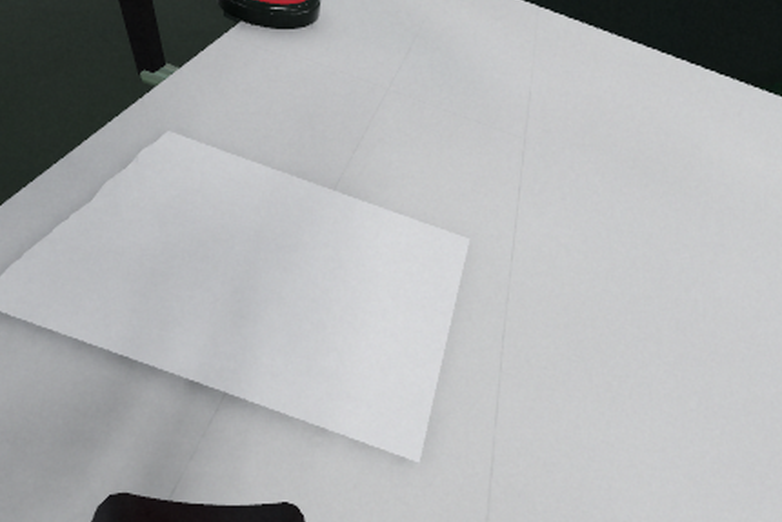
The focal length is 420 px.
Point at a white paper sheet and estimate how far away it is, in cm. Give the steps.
Pixel: (251, 233)
Opposite edges: (71, 216), (443, 350)
Size in the image = sqrt((443 - 71)^2 + (350 - 216)^2) = 395 px
Real size: about 14.7 cm
Distance = focal length * real size / size in the image = 420 * 14.7 / 395 = 15.6 cm
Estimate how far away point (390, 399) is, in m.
0.142
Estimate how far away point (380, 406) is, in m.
0.139
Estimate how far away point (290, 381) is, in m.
0.137
